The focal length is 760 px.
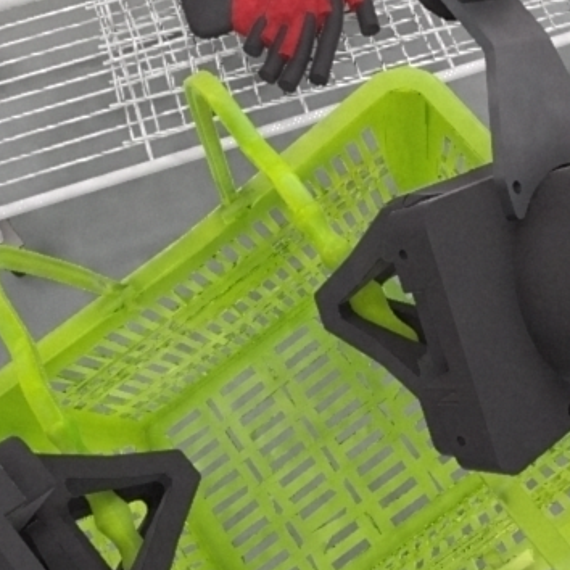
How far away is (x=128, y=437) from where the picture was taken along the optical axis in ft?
1.921

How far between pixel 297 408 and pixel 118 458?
12.70 inches

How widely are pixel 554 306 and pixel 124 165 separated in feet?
2.491

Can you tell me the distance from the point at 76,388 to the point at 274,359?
16.0cm

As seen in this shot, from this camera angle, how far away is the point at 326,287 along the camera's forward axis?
26.2 cm

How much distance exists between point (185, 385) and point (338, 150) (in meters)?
0.237

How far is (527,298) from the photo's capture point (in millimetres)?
178

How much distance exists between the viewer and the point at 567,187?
17.6cm

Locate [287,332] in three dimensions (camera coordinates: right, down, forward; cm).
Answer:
(0.2, 3.6, 59.5)

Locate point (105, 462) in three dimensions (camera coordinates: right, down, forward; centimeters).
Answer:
(-6.0, 5.9, 26.2)

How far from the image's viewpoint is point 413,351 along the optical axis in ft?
0.772

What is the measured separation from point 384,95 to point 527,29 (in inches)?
9.35

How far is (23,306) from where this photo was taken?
829 millimetres

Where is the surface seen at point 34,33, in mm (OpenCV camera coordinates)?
(-312, -315, 941)

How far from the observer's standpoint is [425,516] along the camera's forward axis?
550 mm

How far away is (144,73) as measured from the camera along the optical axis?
2.555 ft

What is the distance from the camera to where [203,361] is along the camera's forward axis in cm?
56.9
